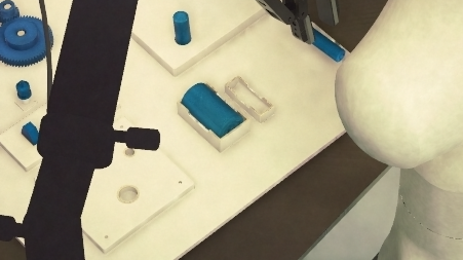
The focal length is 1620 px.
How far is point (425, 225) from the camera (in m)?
1.363
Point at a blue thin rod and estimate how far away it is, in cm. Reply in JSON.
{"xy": [333, 48], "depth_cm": 165.1}
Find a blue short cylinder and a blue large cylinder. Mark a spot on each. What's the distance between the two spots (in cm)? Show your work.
Blue short cylinder: at (182, 26), depth ≈ 163.4 cm
Blue large cylinder: at (197, 106), depth ≈ 158.6 cm
Gap in the image plane ≈ 8.1 cm
Depth gap = 163.4 − 158.6 = 4.8 cm
Straight-line distance = √(gap in the image plane² + depth gap²) = √(8.1² + 4.8²) = 9.4 cm
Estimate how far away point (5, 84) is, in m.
1.639
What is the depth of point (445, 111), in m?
1.166
